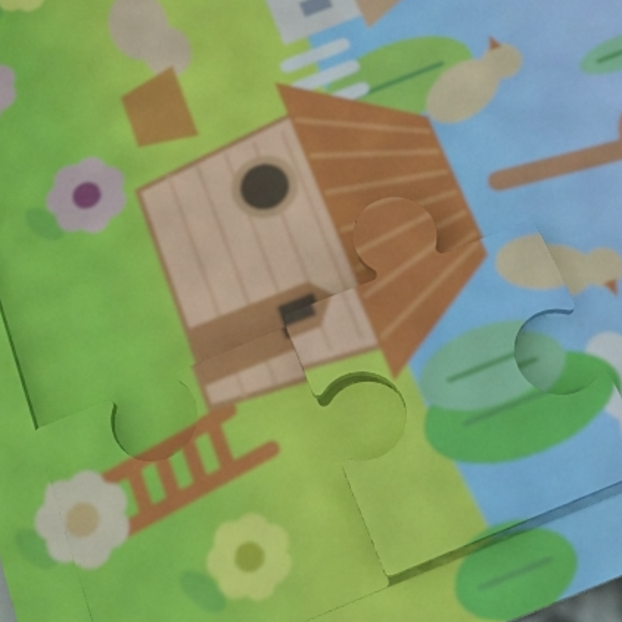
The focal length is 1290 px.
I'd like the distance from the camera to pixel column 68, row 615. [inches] 7.5 inches.
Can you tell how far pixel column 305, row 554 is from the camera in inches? 7.4 inches.
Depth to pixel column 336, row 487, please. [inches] 7.5 inches.
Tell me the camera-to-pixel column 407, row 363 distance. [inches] 7.6 inches.
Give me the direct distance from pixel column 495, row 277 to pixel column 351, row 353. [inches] 1.0 inches.
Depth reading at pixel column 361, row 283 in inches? 8.0 inches.
